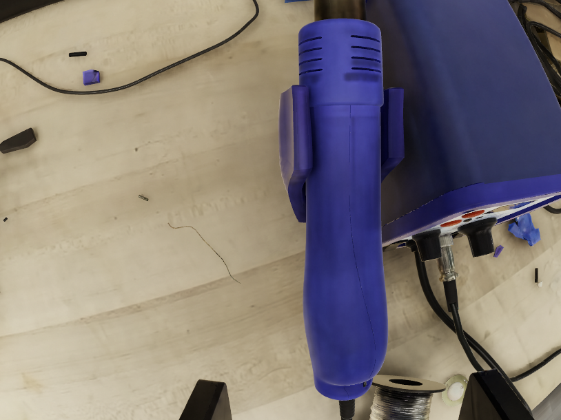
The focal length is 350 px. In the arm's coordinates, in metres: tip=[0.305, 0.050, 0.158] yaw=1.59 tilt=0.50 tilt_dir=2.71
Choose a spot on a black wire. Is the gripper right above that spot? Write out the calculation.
Black wire: pixel (199, 53)
Where the gripper would land: (277, 338)
Error right in the picture ≈ -0.074 m
Error up in the picture ≈ 0.211 m
Picture right, in the arm's axes = (cos(yaw), sin(yaw)) = (cos(1.59), sin(1.59)) = (-0.019, 1.000)
Picture up, in the arm's axes = (-sin(yaw), cos(yaw)) = (-1.000, -0.019)
Move = error right × picture right + error up × picture up = -0.074 × (-0.019, 1.000) + 0.211 × (-1.000, -0.019) = (-0.210, -0.078) m
Target = tip + move = (0.305, 0.050) + (-0.210, -0.078) = (0.095, -0.028) m
Length of the move = √((-0.210)² + (-0.078)²) = 0.224 m
Lined up (within 0.02 m)? 0.224 ≥ 0.02, so no
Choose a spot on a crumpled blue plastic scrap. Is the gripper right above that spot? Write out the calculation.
Crumpled blue plastic scrap: pixel (531, 231)
Where the gripper would land: (277, 338)
Error right in the picture ≈ 0.232 m
Error up in the picture ≈ 0.077 m
Picture right, in the arm's axes = (cos(yaw), sin(yaw)) = (cos(1.59), sin(1.59)) = (-0.019, 1.000)
Picture up, in the arm's axes = (-sin(yaw), cos(yaw)) = (-1.000, -0.019)
Move = error right × picture right + error up × picture up = 0.232 × (-0.019, 1.000) + 0.077 × (-1.000, -0.019) = (-0.081, 0.231) m
Target = tip + move = (0.305, 0.050) + (-0.081, 0.231) = (0.224, 0.281) m
Length of the move = √((-0.081)² + 0.231²) = 0.245 m
Lined up (within 0.02 m)? 0.245 ≥ 0.02, so no
